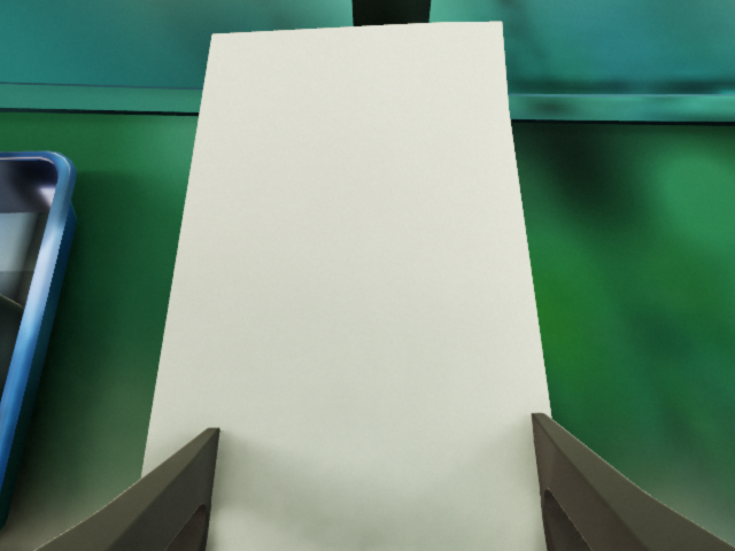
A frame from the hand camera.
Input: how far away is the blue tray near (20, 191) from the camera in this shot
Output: 48.3 centimeters
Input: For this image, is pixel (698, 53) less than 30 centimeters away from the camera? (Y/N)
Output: N
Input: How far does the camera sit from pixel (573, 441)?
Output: 9.1 centimeters
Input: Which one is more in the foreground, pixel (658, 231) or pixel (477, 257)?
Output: pixel (477, 257)
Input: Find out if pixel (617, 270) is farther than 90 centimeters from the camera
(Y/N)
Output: N
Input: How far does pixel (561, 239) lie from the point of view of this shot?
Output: 47.9 centimeters
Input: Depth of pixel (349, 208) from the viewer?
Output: 12.7 centimeters
